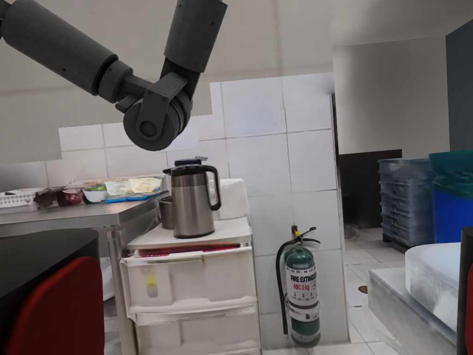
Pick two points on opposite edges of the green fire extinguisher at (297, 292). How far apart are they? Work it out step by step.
Physical size ≈ 46.7 cm
Endpoints: (297, 334), (298, 231)
Size in pixels = √((298 − 297)² + (334 − 231)²) = 103 px
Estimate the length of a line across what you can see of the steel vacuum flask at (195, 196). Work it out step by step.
Physical size ≈ 25.7 cm
Endpoints: (188, 158), (203, 236)
Size in pixels = √((203 − 188)² + (236 − 158)²) = 79 px
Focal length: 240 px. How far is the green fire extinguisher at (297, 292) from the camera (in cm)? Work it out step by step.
Distance = focal length × physical size / size in pixels = 240 × 46.7 / 103 = 108.8 cm
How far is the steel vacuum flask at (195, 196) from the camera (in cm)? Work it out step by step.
Distance = focal length × physical size / size in pixels = 240 × 25.7 / 79 = 78.1 cm
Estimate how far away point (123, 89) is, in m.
0.377
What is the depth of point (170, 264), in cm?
73.2
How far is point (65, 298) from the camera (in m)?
0.050
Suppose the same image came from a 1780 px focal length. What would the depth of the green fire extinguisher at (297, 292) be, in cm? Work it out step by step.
Distance = focal length × physical size / size in pixels = 1780 × 46.7 / 103 = 807.0 cm
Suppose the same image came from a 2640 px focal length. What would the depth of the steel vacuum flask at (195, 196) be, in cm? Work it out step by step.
Distance = focal length × physical size / size in pixels = 2640 × 25.7 / 79 = 858.8 cm
